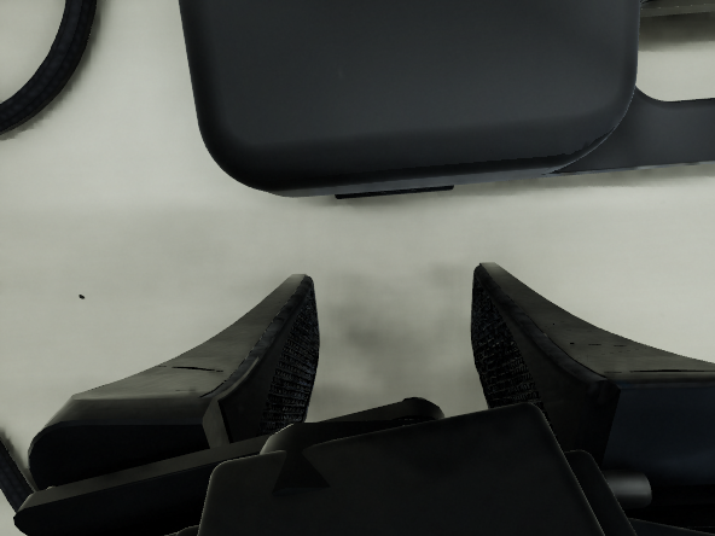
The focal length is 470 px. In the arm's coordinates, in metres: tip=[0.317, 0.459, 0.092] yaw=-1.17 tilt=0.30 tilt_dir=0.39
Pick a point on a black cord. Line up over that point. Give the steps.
Black cord: at (74, 42)
Where the gripper would land: (394, 285)
Offset right in the image: about -0.085 m
Offset up in the image: about 0.073 m
Image right, in the arm's axes = (cos(yaw), sin(yaw)) = (cos(-1.17), sin(-1.17)) = (0.390, -0.921)
Image up, in the arm's axes = (-sin(yaw), cos(yaw)) = (0.921, 0.390)
Move = offset right * image right + offset up * image up = -0.085 * (0.390, -0.921) + 0.073 * (0.921, 0.390) = (0.034, 0.107) m
Goal = tip + move = (0.317, 0.459) + (0.034, 0.107) = (0.351, 0.566) m
Length of the move = sqrt(0.034^2 + 0.107^2) = 0.112 m
Lined up to begin with (within 0.02 m)? 0.112 >= 0.02, so no
